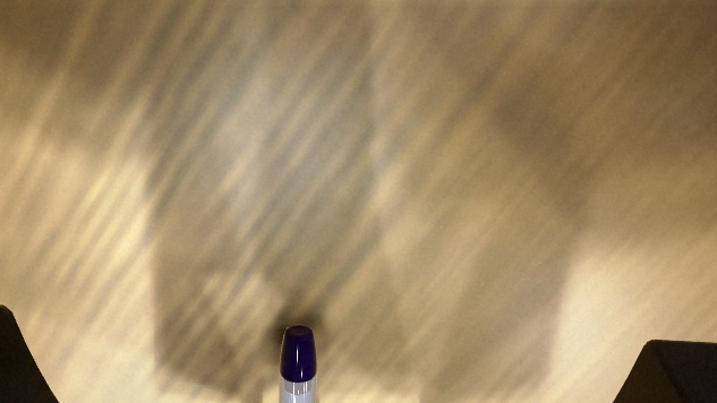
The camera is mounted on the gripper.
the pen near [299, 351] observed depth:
6.1 inches.
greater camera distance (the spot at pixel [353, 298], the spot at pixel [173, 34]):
The spot at pixel [353, 298].
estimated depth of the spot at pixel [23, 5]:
5.3 inches.
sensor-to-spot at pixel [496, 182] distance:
5.9 inches.
